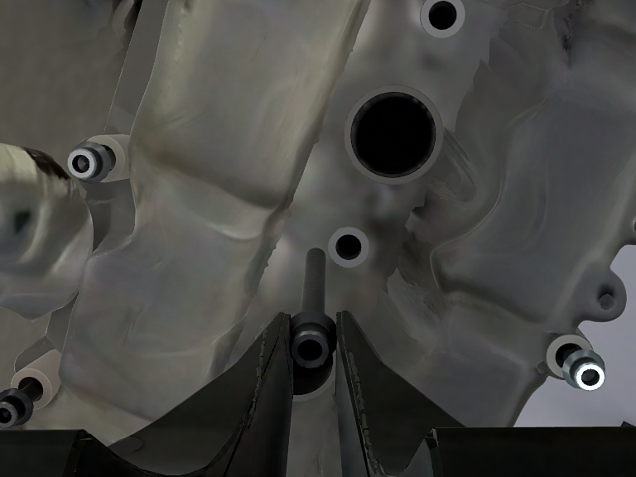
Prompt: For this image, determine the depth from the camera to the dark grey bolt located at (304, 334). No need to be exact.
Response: 0.13 metres.

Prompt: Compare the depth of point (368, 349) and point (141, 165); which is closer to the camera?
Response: Point (368, 349).

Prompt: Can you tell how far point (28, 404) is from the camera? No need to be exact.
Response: 0.20 metres.

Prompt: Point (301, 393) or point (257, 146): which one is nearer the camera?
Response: Point (257, 146).

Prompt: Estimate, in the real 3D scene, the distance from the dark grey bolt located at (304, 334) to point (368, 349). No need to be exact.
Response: 0.02 metres.

